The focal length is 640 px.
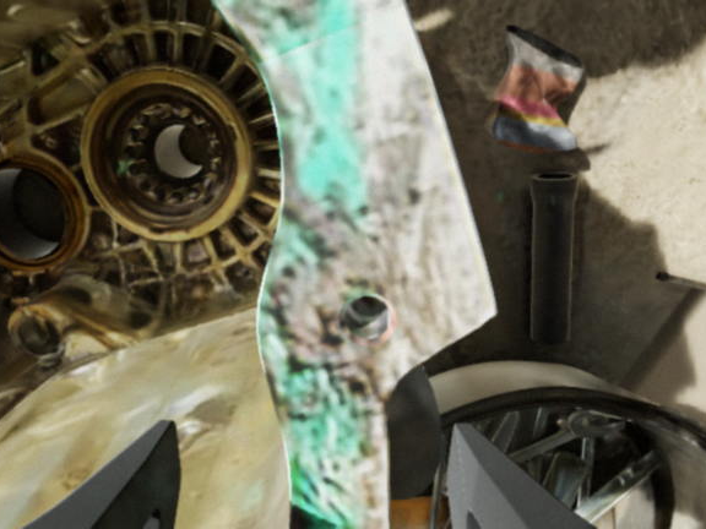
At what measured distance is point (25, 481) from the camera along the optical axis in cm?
27.2

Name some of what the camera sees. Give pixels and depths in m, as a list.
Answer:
- crumpled colourful packaging [541, 83]: 0.475 m
- spanner [575, 416]: 0.464 m
- dark pipe [549, 250]: 0.512 m

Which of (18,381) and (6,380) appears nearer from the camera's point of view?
(18,381)

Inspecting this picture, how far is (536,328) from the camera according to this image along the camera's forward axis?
21.22 inches

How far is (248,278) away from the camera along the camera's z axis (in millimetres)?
449

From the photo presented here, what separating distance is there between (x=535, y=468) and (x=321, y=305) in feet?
1.684

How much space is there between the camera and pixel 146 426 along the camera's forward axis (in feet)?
0.944

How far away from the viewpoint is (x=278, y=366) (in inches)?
3.75

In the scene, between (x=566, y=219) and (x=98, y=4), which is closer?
(x=98, y=4)

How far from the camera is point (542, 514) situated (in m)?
0.080

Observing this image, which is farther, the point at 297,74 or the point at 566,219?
the point at 566,219

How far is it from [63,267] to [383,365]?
417 millimetres

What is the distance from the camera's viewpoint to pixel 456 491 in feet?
0.363

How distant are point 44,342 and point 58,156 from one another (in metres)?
0.129

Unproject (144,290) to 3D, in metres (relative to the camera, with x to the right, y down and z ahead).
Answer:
(-0.150, 0.019, 0.455)

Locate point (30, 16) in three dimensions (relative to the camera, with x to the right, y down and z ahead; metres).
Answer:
(-0.179, -0.138, 0.349)

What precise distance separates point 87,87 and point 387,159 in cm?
38.9

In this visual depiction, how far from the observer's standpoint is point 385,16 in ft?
0.264
